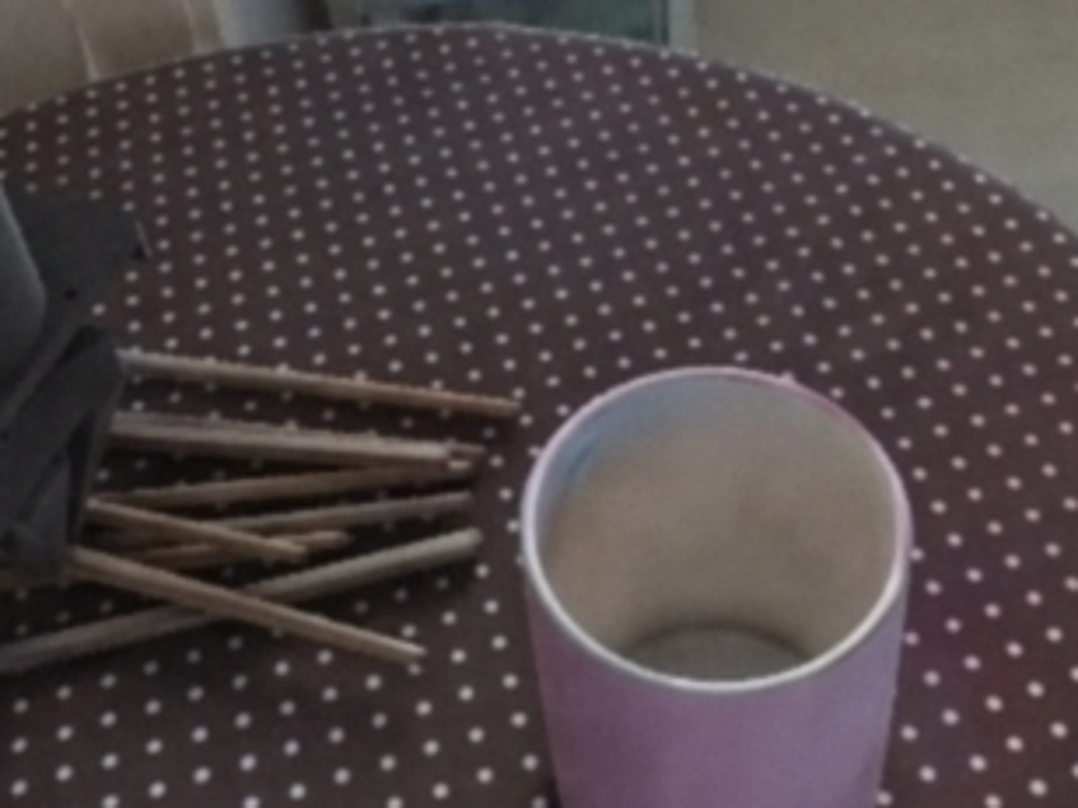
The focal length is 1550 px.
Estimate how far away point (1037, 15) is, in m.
1.771
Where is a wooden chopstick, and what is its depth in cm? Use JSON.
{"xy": [358, 638], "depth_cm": 42.1}
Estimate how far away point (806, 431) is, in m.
0.355
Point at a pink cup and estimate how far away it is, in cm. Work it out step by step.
Pixel: (677, 697)
Endpoints: (539, 669), (902, 621)
Apparent span = √((902 - 539)² + (669 - 621)²) = 366 px
Actual span ≈ 7.7 cm
Depth = focal length · actual span / apparent span = 1550 · 7.7 / 366 = 32.6 cm
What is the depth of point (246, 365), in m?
0.512
